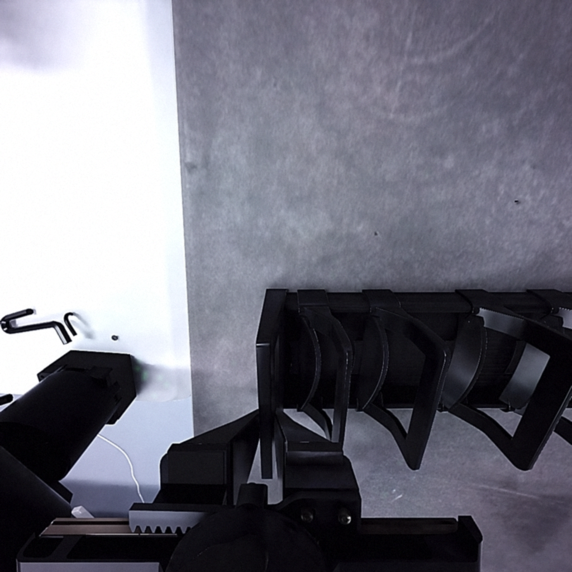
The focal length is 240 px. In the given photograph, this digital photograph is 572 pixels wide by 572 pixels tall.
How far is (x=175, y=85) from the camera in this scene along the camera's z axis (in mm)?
154

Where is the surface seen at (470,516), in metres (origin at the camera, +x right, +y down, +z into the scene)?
(0.073, 0.091, 0.093)

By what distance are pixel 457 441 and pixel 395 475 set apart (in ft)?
0.27

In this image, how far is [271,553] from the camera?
6.8cm

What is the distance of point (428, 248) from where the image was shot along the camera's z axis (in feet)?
0.62

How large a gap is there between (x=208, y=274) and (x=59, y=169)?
0.410 ft

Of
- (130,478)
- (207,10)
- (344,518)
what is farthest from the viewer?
(130,478)

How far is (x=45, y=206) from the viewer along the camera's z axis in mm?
178

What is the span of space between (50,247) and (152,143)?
0.12 meters

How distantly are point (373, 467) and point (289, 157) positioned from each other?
1.116ft

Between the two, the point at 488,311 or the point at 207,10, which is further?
the point at 488,311

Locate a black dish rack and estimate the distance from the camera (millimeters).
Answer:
(349, 369), 135 millimeters

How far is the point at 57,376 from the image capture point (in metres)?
0.18

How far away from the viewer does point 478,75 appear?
5.98 inches

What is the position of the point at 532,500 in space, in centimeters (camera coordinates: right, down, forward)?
(31.1, 27.0, 29.8)

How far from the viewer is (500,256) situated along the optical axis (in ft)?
0.63

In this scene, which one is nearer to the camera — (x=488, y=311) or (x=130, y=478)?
(x=488, y=311)

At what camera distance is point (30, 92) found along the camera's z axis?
153 mm
